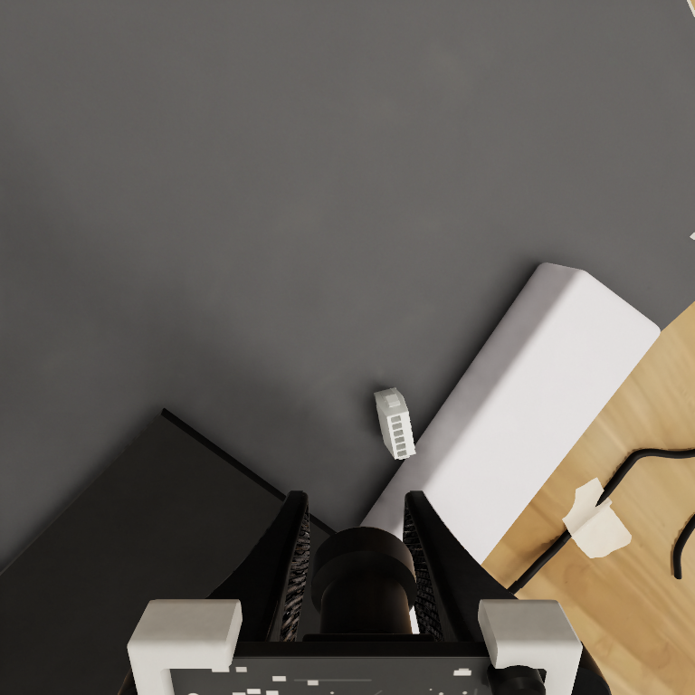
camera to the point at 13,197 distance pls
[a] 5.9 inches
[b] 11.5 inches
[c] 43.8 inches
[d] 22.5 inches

a

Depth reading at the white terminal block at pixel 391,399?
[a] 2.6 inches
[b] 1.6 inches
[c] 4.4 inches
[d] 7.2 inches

d

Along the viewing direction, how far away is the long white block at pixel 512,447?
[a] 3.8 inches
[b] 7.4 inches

b

